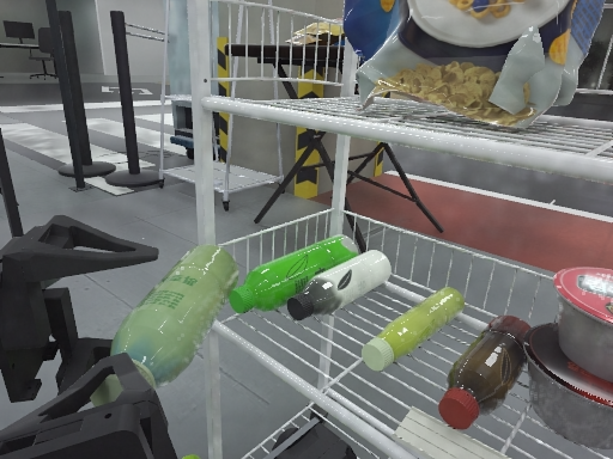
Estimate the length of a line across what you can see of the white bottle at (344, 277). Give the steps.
True span ≈ 5.0 cm
Opposite edges: (338, 265), (355, 298)
Apparent span = √((355 - 338)² + (298 - 265)²) = 37 px
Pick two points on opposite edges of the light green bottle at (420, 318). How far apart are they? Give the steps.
True span ≈ 3.9 cm
Opposite edges: (412, 307), (432, 335)
Apparent span = √((432 - 412)² + (335 - 307)²) = 34 px
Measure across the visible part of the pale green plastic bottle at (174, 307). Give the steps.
True span ≈ 5.0 cm
Opposite edges: (151, 290), (208, 333)
Apparent span = √((208 - 151)² + (333 - 290)²) = 71 px
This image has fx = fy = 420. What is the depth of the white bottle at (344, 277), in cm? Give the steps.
Distance from the camera = focal length × true span / apparent span = 420 × 5.0 / 37 = 56.8 cm
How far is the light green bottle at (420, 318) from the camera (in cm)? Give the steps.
Distance from the camera = focal length × true span / apparent span = 420 × 3.9 / 34 = 48.2 cm
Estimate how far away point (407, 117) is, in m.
0.401
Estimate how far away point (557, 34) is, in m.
0.312
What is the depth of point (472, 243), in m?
1.763
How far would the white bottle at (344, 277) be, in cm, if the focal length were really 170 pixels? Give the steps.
Distance from the camera = focal length × true span / apparent span = 170 × 5.0 / 37 = 23.0 cm
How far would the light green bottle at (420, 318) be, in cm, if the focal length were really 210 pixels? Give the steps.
Distance from the camera = focal length × true span / apparent span = 210 × 3.9 / 34 = 24.1 cm
